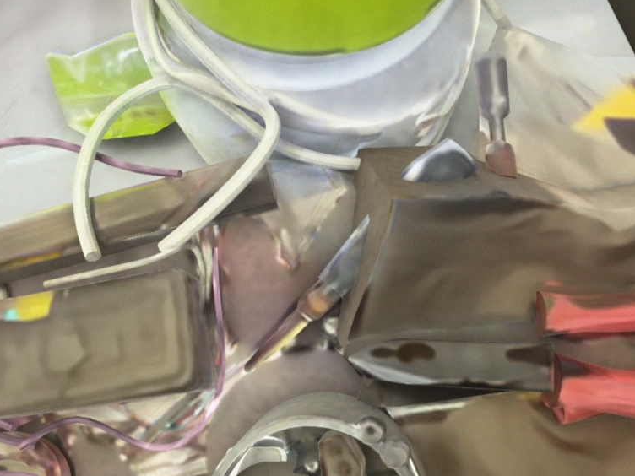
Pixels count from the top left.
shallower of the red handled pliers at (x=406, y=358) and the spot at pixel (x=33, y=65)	red handled pliers at (x=406, y=358)
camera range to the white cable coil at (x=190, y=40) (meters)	0.194
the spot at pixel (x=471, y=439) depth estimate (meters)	0.172
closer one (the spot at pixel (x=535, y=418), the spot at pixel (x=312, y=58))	spot at pixel (x=535, y=418)
